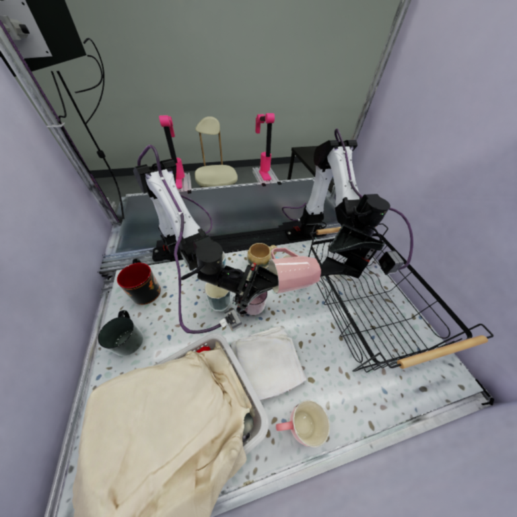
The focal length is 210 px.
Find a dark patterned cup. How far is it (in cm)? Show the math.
Location: (138, 286)
Endpoints: (125, 267), (155, 299)
Size in the image = √((155 - 125)² + (299 - 267)²) = 44 px
True size ≈ 15.0 cm
Depth = focal length × true size / size in the image = 210 × 15.0 / 44 = 71.6 cm
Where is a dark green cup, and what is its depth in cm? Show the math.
Location: (114, 335)
Endpoints: (107, 321), (135, 351)
Size in the image = √((135 - 107)² + (351 - 321)²) = 41 px
True size ≈ 11.9 cm
Depth = focal length × true size / size in the image = 210 × 11.9 / 41 = 61.0 cm
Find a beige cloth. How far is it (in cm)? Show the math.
Location: (188, 425)
Endpoints: (82, 429), (243, 429)
Size in the image = 243 - 82 = 161 px
True size ≈ 31.2 cm
Depth = focal length × true size / size in the image = 210 × 31.2 / 161 = 40.7 cm
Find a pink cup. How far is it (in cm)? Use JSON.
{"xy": [305, 277], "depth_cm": 46.7}
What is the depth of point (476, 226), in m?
0.589
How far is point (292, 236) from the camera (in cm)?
98.7
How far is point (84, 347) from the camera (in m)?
0.661
